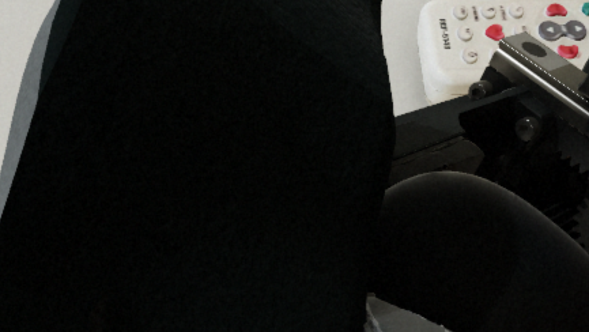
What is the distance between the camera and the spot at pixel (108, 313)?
70 millimeters

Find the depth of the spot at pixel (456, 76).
353 millimeters

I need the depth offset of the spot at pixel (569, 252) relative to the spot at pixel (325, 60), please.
30 millimeters

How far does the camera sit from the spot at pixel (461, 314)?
114 millimeters

